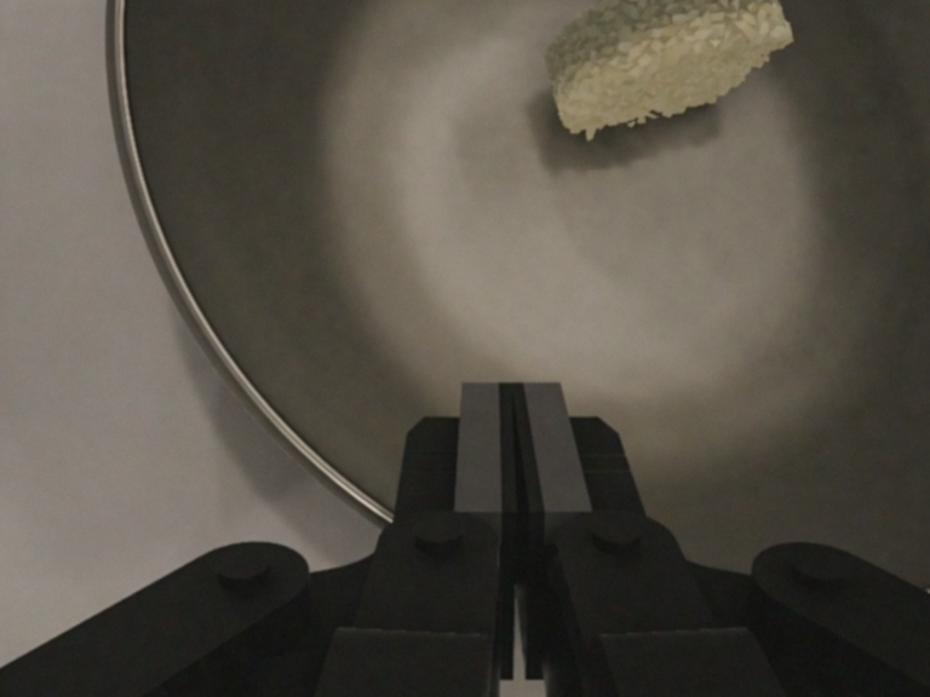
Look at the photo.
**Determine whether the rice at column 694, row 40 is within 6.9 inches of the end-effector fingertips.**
Yes

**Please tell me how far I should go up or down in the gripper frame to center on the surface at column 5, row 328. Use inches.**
The up/down move of the end effector in its own frame that lines it up with the surface at column 5, row 328 is 1.0 inches down.

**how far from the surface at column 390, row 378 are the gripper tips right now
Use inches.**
Right now, the surface at column 390, row 378 is 4.3 inches from the gripper tips.

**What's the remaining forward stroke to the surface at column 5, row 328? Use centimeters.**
Projected onto the approach axis, the distance from the fingertips to the surface at column 5, row 328 comes to 12.0 centimeters.

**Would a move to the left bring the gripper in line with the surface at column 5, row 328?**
Yes

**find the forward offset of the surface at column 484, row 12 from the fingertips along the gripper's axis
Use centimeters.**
The remaining forward travel before the fingers are even with the surface at column 484, row 12 is 16.9 centimeters.

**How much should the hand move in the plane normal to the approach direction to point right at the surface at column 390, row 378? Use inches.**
The alignment correction needed for the surface at column 390, row 378 in the gripper's own frame is 0.9 inches left and 1.2 inches down.

